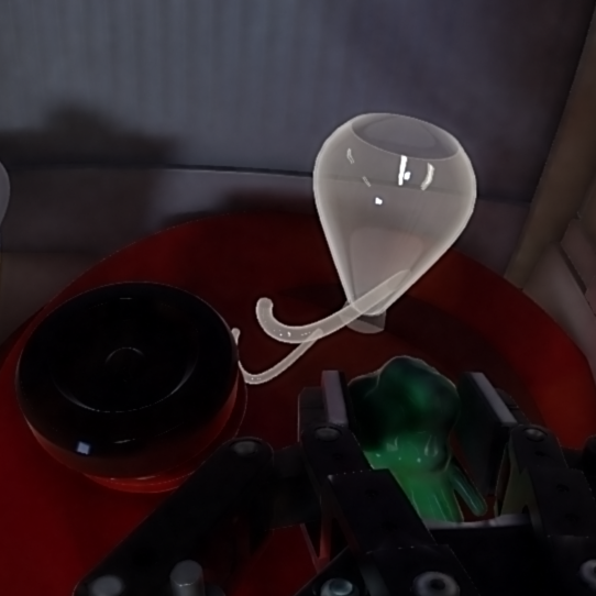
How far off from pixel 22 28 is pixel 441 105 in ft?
0.622

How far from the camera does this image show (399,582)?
0.213 ft

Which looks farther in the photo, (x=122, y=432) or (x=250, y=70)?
(x=250, y=70)

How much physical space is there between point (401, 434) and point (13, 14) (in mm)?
231

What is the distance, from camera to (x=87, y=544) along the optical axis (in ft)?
0.483

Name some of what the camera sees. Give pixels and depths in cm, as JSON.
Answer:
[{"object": "translucent vessel", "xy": [407, 195], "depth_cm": 17.8}, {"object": "black disc", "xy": [95, 374], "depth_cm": 15.9}]

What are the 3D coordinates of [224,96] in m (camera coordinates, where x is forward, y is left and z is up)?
(0.232, 0.031, 0.091)

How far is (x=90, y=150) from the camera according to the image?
0.245 metres

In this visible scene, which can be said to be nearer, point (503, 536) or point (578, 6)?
point (503, 536)

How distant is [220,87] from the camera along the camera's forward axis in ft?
0.750

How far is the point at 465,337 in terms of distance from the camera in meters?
0.237

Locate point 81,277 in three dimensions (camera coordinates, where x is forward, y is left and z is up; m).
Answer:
(0.216, 0.090, 0.010)

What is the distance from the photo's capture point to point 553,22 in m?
0.203

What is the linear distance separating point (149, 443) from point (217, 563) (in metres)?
0.053

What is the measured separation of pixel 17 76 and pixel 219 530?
0.225m

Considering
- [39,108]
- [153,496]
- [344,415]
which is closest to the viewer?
[344,415]

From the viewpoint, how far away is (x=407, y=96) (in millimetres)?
232

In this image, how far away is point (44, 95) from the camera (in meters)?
0.224
